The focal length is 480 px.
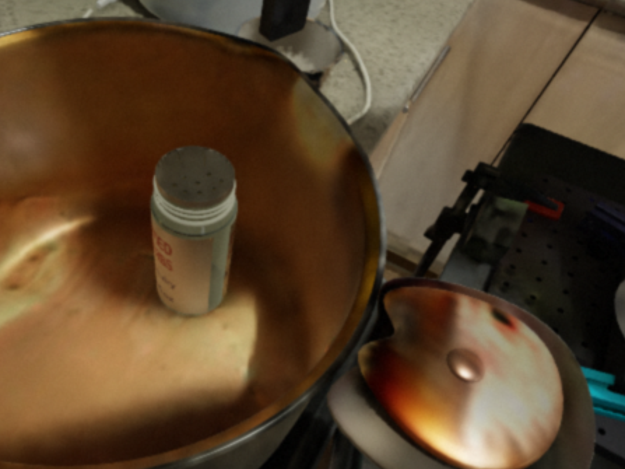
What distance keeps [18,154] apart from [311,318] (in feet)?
0.655

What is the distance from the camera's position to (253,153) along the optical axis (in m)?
0.289

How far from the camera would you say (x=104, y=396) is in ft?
0.822

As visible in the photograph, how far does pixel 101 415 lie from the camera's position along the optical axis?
244 millimetres

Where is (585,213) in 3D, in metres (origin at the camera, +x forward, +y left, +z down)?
(0.589, -0.289, -0.019)

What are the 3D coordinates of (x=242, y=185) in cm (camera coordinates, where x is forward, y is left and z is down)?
(31.1, 4.7, -3.1)

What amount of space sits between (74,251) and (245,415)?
6.32 inches

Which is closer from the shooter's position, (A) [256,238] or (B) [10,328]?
(B) [10,328]

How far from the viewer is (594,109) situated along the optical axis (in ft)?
3.430

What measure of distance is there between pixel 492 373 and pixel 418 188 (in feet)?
3.968

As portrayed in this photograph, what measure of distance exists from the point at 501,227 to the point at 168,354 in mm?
377

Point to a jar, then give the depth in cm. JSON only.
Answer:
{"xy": [210, 237], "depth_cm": 23.9}

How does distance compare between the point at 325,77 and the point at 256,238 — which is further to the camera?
the point at 325,77

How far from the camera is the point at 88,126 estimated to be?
11.02 inches

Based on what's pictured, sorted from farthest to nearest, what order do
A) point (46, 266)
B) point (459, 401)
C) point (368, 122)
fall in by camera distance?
point (368, 122)
point (46, 266)
point (459, 401)

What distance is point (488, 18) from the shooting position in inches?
39.94

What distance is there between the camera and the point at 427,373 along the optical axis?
135mm

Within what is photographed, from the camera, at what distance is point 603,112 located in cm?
104.3
